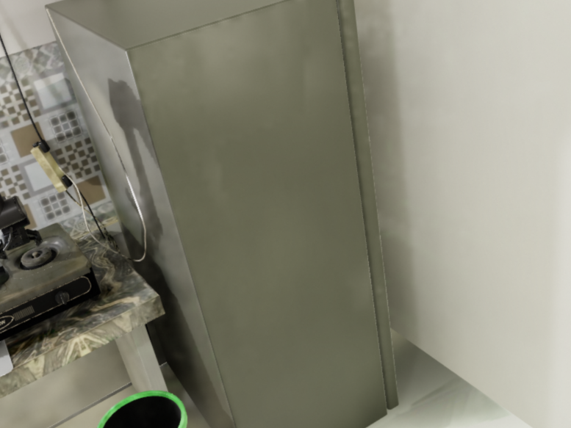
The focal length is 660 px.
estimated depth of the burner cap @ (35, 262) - 2.36 m.
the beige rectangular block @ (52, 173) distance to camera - 2.57 m.
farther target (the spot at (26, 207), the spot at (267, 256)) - The spot at (26, 207).
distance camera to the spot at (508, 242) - 2.31 m.
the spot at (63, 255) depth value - 2.38 m.
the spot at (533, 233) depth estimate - 2.19 m.
